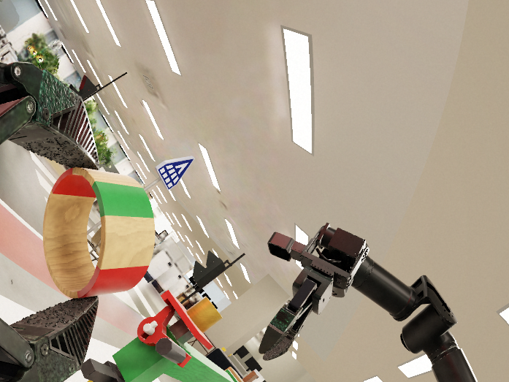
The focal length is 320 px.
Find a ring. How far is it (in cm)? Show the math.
Location: (115, 276)
Endpoints: (98, 170), (98, 295)
Apparent size = 295 - 170 = 125 px
Real size: about 6.8 cm
Depth = focal length * real size / apparent size = 320 * 6.8 / 125 = 17.4 cm
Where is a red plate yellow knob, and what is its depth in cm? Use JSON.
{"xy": [184, 331], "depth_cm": 25.0}
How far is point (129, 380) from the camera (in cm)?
23.1
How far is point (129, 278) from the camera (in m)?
0.172
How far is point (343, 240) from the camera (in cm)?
55.4
